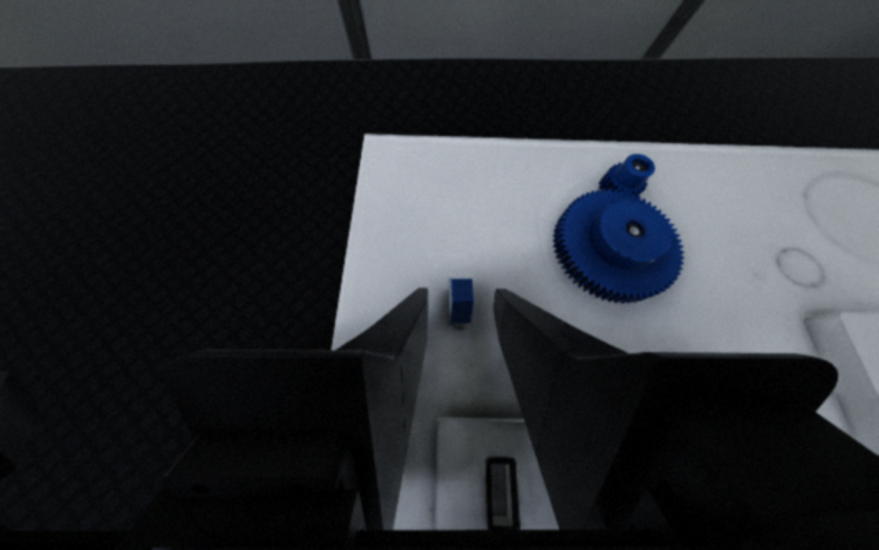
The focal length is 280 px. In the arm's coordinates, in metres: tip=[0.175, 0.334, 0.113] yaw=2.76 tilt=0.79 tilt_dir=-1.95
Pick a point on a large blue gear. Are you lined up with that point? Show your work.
Large blue gear: at (587, 230)
Going straight down, the gripper lands at: (456, 313)
Offset right in the picture ~ 0.068 m
Offset up in the picture ~ 0.041 m
Picture right, in the arm's axes = (cos(yaw), sin(yaw)) = (cos(2.76), sin(2.76)) = (-0.928, 0.372)
Picture up, in the arm's axes = (-sin(yaw), cos(yaw)) = (-0.372, -0.928)
Move = offset right * picture right + offset up * picture up = 0.068 * (-0.928, 0.372) + 0.041 * (-0.372, -0.928) = (-0.078, -0.013) m
Goal = tip + move = (0.175, 0.334) + (-0.078, -0.013) = (0.097, 0.321) m
Distance to move = sqrt((-0.078)**2 + (-0.013)**2) = 0.079 m
Lined up (within 0.02 m)? 0.079 >= 0.02, so no
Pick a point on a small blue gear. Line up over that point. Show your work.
Small blue gear: at (617, 173)
Going straight down, the gripper lands at: (456, 313)
Offset right in the picture ~ 0.088 m
Offset up in the picture ~ 0.075 m
Picture right, in the arm's axes = (cos(yaw), sin(yaw)) = (cos(2.76), sin(2.76)) = (-0.928, 0.372)
Picture up, in the arm's axes = (-sin(yaw), cos(yaw)) = (-0.372, -0.928)
Move = offset right * picture right + offset up * picture up = 0.088 * (-0.928, 0.372) + 0.075 * (-0.372, -0.928) = (-0.110, -0.037) m
Goal = tip + move = (0.175, 0.334) + (-0.110, -0.037) = (0.065, 0.297) m
Distance to move = sqrt((-0.110)**2 + (-0.037)**2) = 0.116 m
Already lined up (within 0.02 m)? 0.116 >= 0.02, so no
